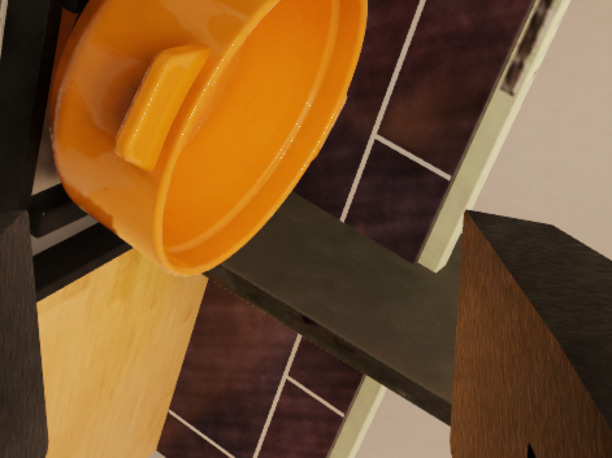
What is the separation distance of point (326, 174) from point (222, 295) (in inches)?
3.78

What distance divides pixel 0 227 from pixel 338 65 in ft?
0.69

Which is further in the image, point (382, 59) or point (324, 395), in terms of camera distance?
point (324, 395)

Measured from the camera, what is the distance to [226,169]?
297 mm

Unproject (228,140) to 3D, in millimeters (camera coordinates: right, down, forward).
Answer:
(-24, -27, 301)

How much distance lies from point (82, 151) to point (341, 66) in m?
0.09

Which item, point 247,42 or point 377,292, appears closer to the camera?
point 247,42

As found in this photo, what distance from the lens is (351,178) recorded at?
16.80 inches

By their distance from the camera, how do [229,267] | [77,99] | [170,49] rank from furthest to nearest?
[229,267]
[77,99]
[170,49]

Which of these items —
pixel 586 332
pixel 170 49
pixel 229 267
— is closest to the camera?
pixel 586 332

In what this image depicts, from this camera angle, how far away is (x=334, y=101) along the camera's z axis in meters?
0.29

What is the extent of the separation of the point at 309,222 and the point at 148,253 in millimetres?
190

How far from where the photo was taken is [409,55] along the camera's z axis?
39.2cm

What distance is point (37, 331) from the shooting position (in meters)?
0.10

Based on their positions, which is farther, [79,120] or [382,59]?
[382,59]

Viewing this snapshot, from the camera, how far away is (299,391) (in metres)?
0.49

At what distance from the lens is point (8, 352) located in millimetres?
85

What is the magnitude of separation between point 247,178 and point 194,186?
0.053 feet

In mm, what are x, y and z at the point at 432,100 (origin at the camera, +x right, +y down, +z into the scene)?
(50, -51, 394)

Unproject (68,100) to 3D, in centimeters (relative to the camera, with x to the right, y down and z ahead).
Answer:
(-5.5, -3.0, 22.6)

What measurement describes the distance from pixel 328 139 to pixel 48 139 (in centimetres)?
16.6

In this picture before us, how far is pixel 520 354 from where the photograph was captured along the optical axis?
2.76 inches

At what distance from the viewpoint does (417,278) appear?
1.370 ft
